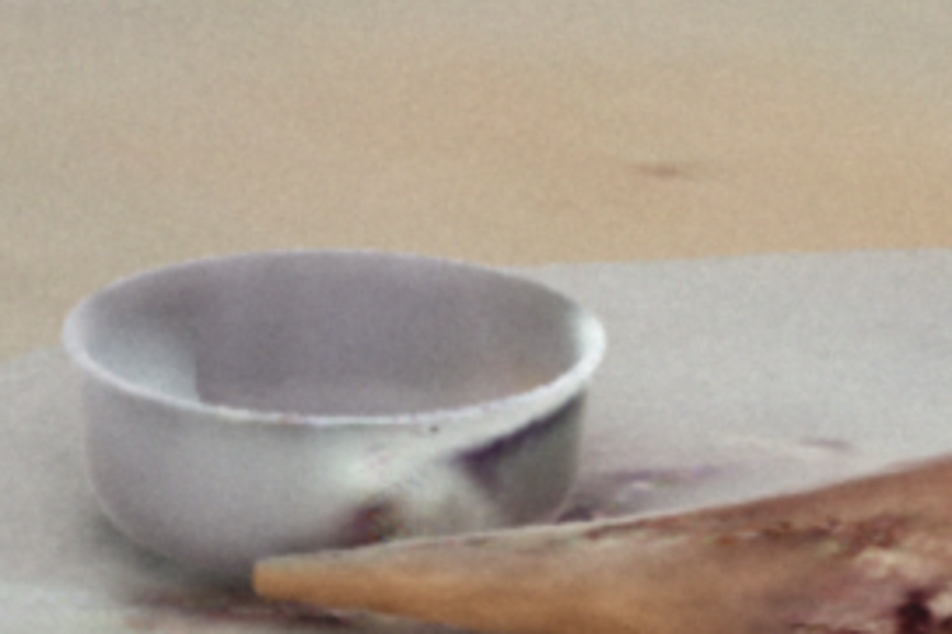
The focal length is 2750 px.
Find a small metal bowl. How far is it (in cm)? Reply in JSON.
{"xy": [463, 432], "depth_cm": 67.1}
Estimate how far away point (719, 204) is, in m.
2.089
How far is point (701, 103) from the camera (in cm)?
236.6
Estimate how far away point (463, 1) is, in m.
2.673
